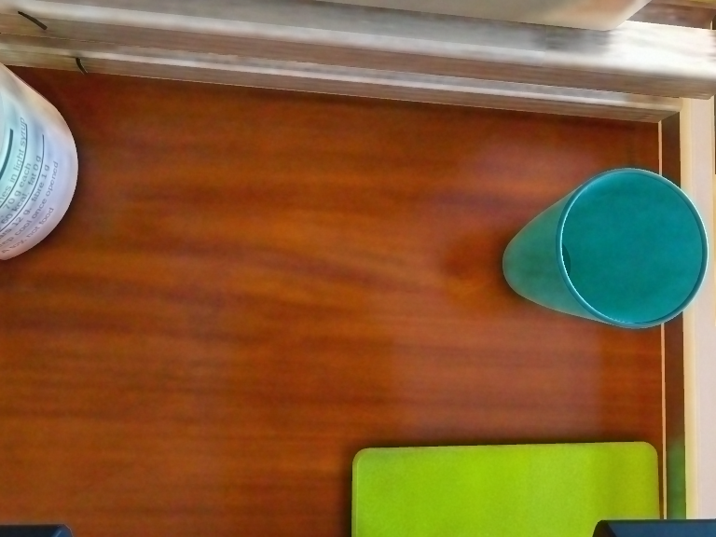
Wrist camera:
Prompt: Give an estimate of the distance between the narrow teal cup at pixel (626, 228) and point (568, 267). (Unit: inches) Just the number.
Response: 1.2

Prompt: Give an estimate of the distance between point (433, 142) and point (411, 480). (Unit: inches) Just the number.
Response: 4.5

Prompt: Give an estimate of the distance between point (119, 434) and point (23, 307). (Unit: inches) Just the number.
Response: 2.0

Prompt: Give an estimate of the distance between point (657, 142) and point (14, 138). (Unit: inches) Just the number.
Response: 8.2

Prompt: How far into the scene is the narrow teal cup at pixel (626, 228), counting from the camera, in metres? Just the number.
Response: 0.147

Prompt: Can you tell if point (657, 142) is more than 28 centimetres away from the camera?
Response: No

